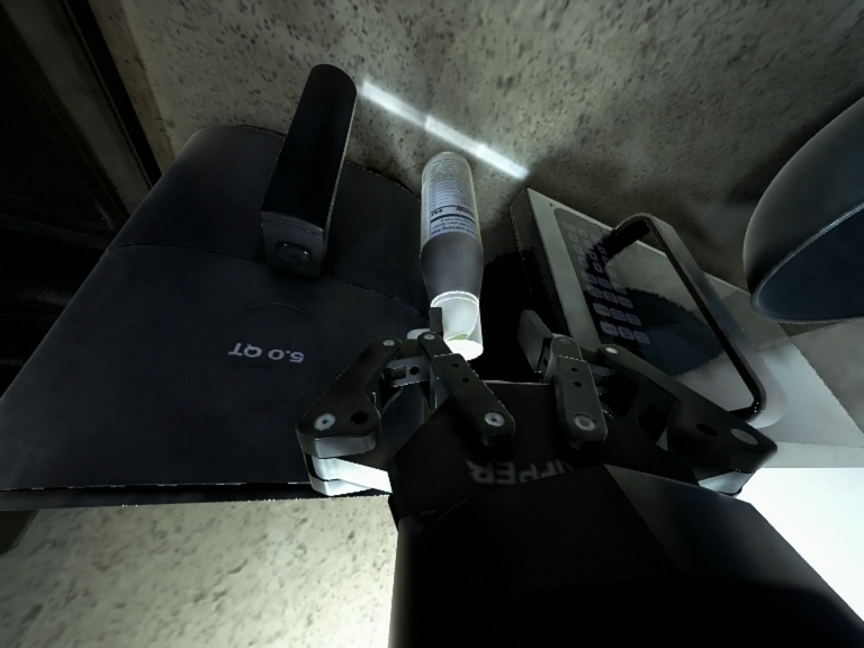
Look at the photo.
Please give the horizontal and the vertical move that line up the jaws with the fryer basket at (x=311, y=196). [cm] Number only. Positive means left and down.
[9.9, -7.3]
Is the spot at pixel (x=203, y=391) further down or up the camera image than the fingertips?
down
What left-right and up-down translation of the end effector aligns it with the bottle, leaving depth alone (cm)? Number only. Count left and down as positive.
[2.4, -5.5]
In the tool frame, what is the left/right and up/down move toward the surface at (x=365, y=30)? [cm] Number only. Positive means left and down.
[8.1, -18.1]
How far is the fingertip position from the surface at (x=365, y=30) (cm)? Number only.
22.7
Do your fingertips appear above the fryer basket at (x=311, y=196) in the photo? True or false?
false
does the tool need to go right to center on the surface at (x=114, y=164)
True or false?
false
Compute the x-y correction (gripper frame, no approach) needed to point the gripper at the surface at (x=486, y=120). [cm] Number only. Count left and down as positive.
[-1.8, -13.4]
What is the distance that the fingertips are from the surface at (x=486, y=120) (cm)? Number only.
19.7
